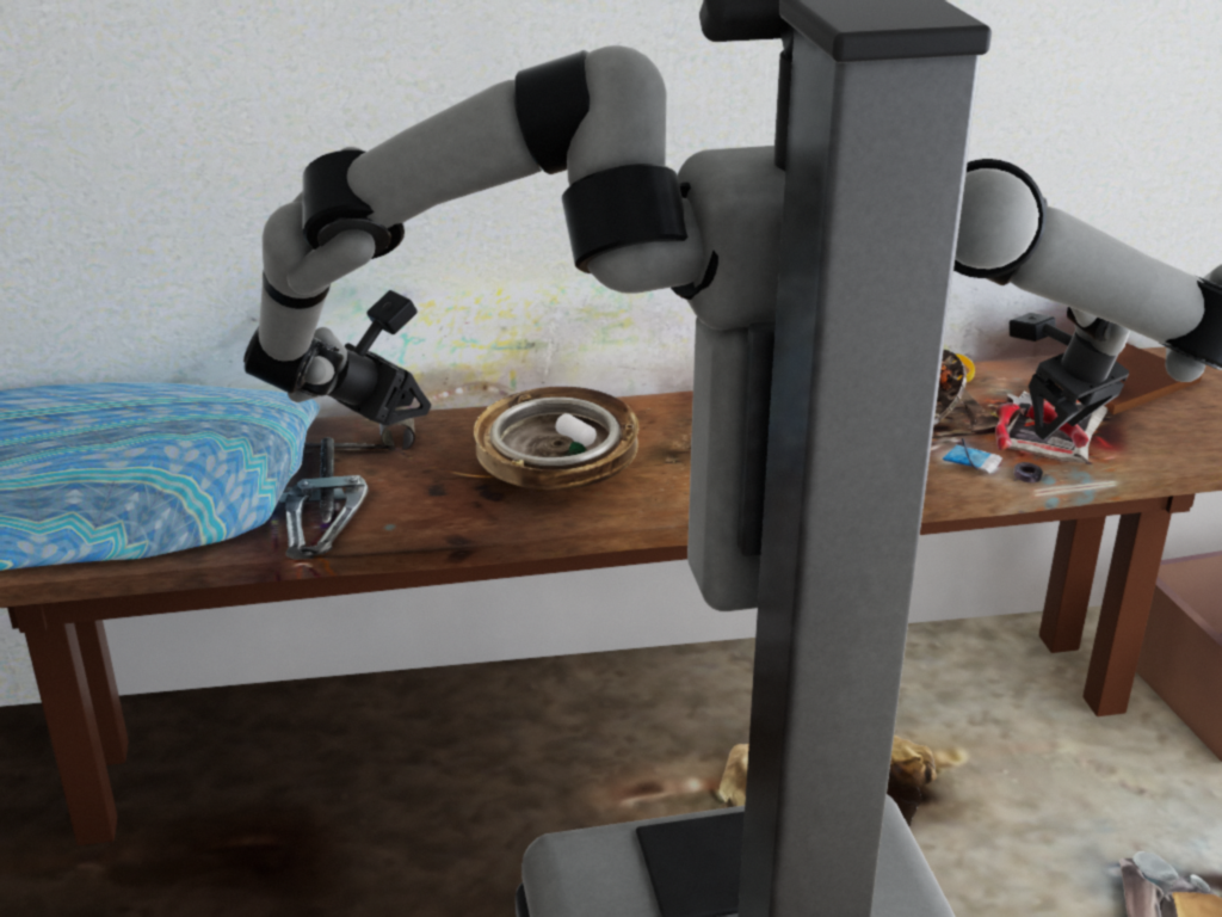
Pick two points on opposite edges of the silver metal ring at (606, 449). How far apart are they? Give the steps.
Actual size ≈ 16.6 cm
Edge pixels: (489, 434), (619, 434)
Apparent size = 619 - 489 = 130 px
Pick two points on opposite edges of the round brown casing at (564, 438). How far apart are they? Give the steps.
Actual size ≈ 20.8 cm
Edge pixels: (474, 438), (636, 438)
Apparent size = 636 - 474 = 162 px
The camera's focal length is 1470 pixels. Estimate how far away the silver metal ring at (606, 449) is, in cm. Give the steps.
Depth = focal length · actual size / apparent size = 1470 · 16.6 / 130 = 187.7 cm
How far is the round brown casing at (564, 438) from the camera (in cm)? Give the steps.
Depth = focal length · actual size / apparent size = 1470 · 20.8 / 162 = 188.7 cm
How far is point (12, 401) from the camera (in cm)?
196.6
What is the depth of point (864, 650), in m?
1.222
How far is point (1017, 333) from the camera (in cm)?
182.8
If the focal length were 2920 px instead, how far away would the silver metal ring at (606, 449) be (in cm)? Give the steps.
Depth = focal length · actual size / apparent size = 2920 · 16.6 / 130 = 372.9 cm
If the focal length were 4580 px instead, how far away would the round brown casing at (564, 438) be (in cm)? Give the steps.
Depth = focal length · actual size / apparent size = 4580 · 20.8 / 162 = 588.0 cm
